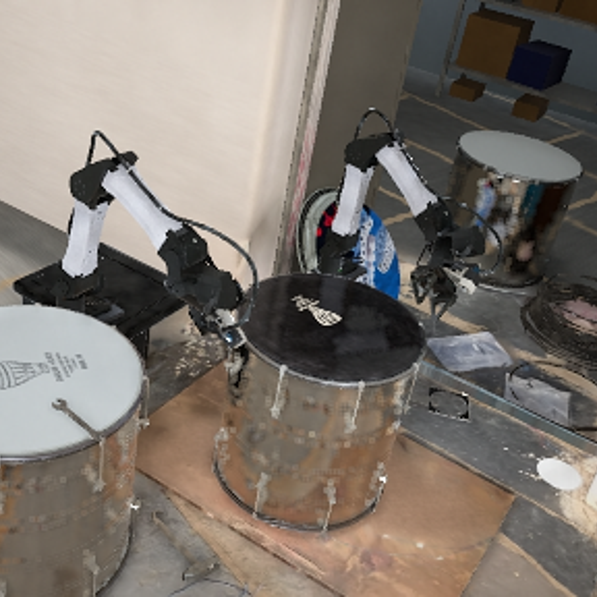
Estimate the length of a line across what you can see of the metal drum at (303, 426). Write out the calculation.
Real size ≈ 60.8 cm
Opposite edges: (272, 526), (350, 280)
Apparent size = sqrt((350 - 272)^2 + (526 - 280)^2) = 258 px
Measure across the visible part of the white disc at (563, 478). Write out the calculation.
Real size ≈ 10.7 cm
Opposite edges: (545, 460), (574, 489)
Apparent size = sqrt((574 - 545)^2 + (489 - 460)^2) = 41 px
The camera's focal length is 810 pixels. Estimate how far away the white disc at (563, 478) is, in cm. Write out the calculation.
Distance = focal length * real size / apparent size = 810 * 10.7 / 41 = 211.4 cm
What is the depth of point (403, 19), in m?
2.648
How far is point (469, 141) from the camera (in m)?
3.017
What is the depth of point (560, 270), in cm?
323.5
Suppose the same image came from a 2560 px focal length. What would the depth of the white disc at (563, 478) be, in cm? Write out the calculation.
Distance = focal length * real size / apparent size = 2560 * 10.7 / 41 = 668.1 cm
